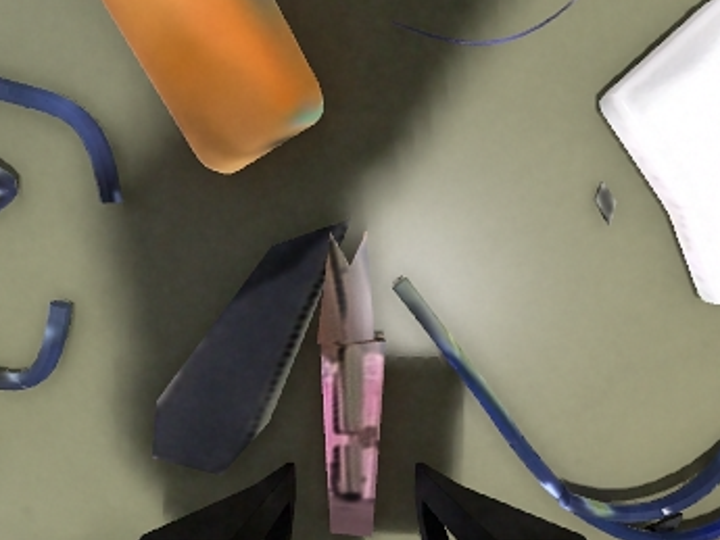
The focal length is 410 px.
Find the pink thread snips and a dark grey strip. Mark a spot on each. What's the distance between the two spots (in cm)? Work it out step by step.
Pink thread snips: at (343, 382), depth ≈ 14.3 cm
Dark grey strip: at (218, 370), depth ≈ 14.8 cm
Offset across the image ≈ 4.5 cm
Depth offset = 14.8 − 14.3 = 0.5 cm
Straight-line distance = √(offset across the image² + depth offset²) = √(4.5² + 0.5²) = 4.5 cm
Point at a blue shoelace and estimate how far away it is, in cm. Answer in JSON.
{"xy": [689, 538], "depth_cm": 15.9}
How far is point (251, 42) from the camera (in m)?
0.107
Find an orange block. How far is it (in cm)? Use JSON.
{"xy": [230, 57], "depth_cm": 10.8}
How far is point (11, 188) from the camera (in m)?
0.132
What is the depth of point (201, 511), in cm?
9.6
